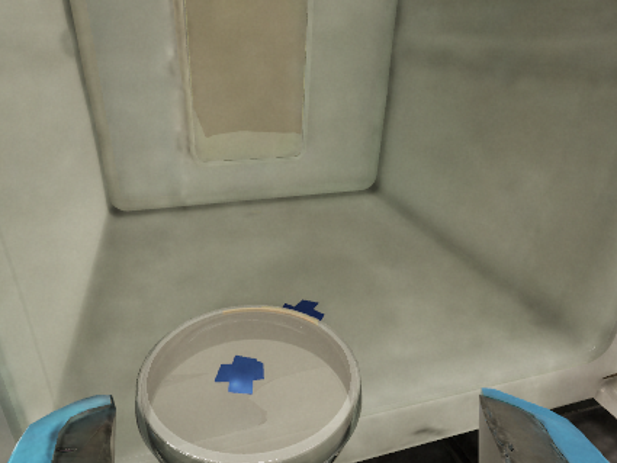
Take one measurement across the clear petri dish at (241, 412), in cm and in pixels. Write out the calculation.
True span ≈ 8.7 cm
Opposite edges: (135, 397), (361, 397)
Apparent span = 361 − 135 = 226 px
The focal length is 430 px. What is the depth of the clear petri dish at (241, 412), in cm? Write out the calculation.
Depth = focal length × true span ÷ apparent span = 430 × 8.7 ÷ 226 = 16.6 cm
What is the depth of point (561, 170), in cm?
23.8
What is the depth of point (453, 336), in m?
0.237
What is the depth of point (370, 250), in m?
0.329
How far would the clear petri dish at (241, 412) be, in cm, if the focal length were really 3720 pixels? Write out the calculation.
Depth = focal length × true span ÷ apparent span = 3720 × 8.7 ÷ 226 = 143.2 cm
